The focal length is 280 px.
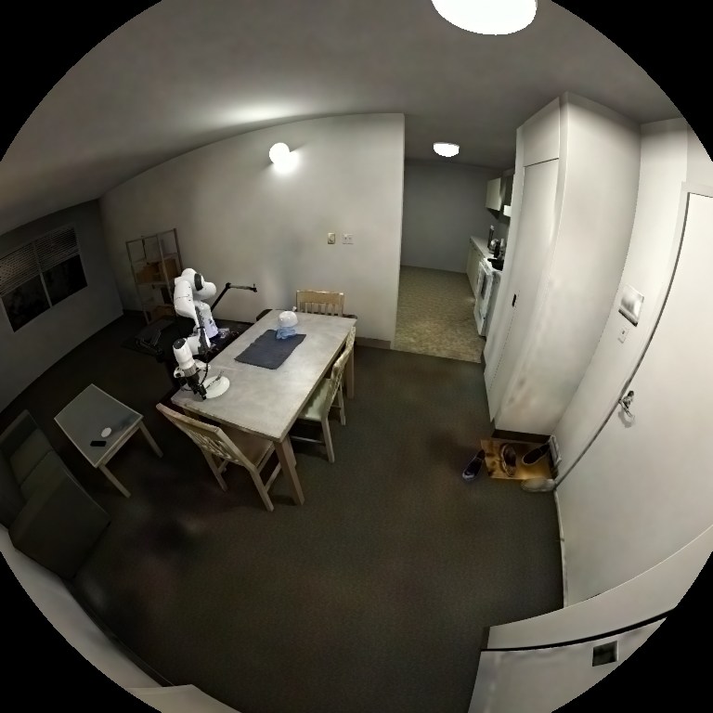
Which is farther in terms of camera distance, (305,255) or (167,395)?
(305,255)

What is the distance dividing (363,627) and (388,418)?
1.61 meters

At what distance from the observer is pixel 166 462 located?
70.03 inches

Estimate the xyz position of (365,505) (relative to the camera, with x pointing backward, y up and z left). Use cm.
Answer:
(-162.6, -95.8, -5.7)

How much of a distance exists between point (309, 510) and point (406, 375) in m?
1.64

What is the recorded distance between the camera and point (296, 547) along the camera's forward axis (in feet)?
4.48

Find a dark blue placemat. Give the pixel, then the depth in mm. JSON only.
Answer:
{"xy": [267, 348], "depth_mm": 1770}

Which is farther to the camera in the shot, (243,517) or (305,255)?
(305,255)

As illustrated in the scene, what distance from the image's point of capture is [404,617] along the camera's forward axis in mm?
1001

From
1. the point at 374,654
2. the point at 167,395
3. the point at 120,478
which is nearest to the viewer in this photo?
the point at 374,654

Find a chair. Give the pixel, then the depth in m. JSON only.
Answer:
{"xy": [326, 297], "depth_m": 2.249}

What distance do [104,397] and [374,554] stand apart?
8.066 feet

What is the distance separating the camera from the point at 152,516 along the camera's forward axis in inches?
53.99

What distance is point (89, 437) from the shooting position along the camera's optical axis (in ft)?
4.42

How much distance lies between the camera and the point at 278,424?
4.028ft

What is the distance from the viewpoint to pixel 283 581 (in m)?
1.17

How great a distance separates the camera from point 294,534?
1439 millimetres

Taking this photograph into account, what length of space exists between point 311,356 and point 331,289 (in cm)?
147.2

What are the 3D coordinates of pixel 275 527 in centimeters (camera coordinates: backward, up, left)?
(-146.5, -106.5, 50.5)
